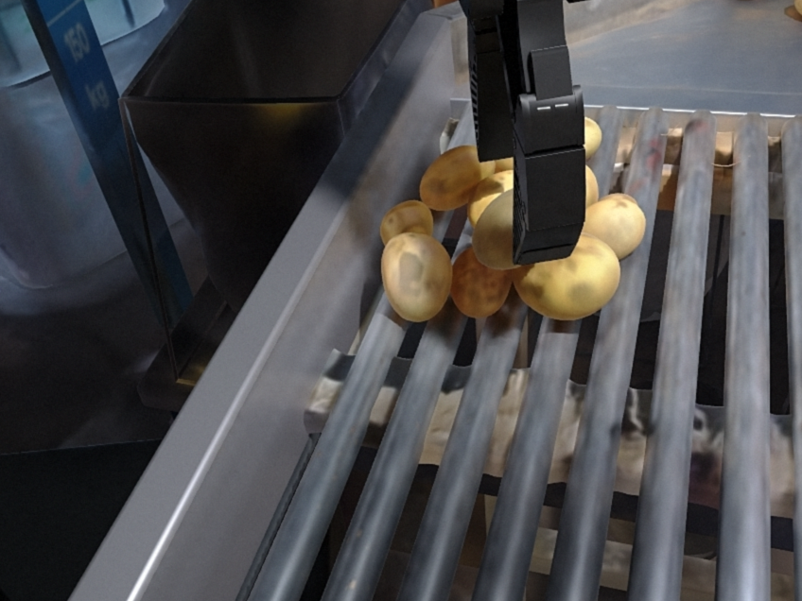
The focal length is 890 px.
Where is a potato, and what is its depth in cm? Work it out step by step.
Position in the image: (403, 272)
Endpoints: (417, 232), (417, 321)
Apparent size = 321 - 232 = 89 px
Real size ~ 4.9 cm
Depth = focal length * real size / apparent size = 890 * 4.9 / 89 = 49.0 cm
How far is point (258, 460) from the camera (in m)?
0.421
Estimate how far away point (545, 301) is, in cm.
46.1
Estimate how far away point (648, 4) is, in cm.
73.6
